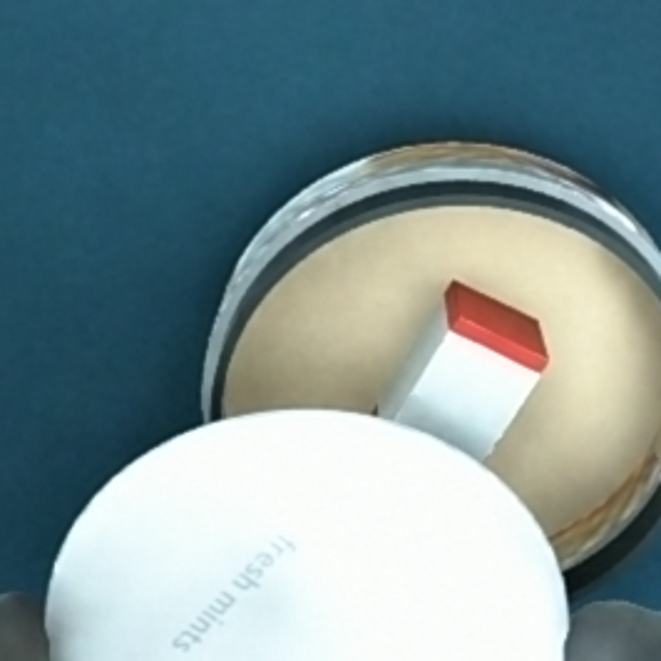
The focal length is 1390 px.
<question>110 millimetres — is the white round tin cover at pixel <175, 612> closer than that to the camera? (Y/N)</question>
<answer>N</answer>
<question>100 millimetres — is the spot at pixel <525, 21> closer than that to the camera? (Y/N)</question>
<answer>N</answer>
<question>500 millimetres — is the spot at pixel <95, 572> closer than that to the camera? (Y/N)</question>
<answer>Y</answer>
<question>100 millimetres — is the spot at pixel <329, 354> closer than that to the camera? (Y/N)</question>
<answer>N</answer>
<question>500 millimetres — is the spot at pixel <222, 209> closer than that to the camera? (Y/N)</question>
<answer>Y</answer>
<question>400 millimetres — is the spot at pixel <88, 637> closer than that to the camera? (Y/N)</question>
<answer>Y</answer>
